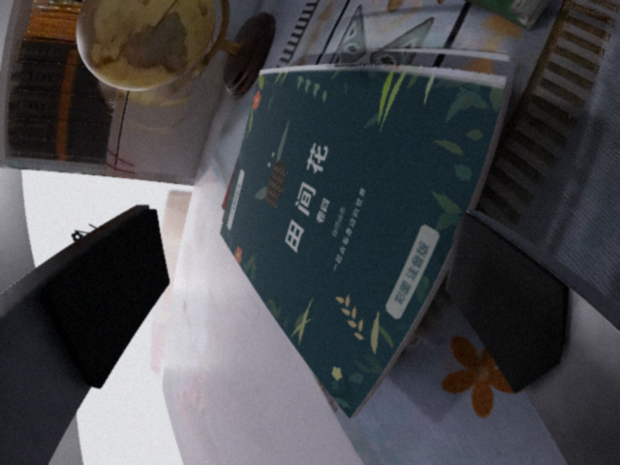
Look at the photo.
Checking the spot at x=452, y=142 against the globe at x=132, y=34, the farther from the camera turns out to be the globe at x=132, y=34.
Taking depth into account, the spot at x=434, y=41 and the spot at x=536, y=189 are 11.3 centimetres apart.
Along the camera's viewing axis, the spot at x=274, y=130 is 21.8 centimetres out.
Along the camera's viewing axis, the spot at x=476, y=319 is 6.1 centimetres out.
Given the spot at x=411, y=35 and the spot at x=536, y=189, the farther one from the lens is the spot at x=411, y=35.
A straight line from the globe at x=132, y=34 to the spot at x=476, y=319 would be 36.5 centimetres long.
